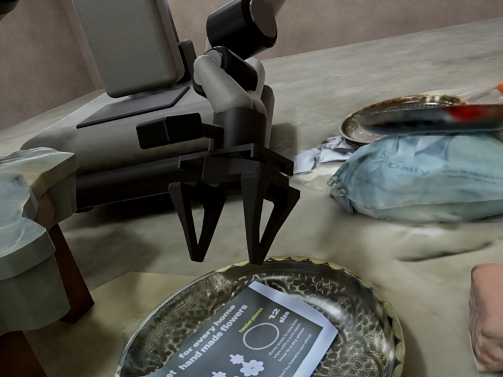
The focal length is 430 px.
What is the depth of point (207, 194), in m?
0.453
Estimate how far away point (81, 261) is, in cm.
76.9
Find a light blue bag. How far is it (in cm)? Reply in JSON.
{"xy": [492, 165], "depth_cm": 58.9}
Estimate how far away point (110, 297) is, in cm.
63.8
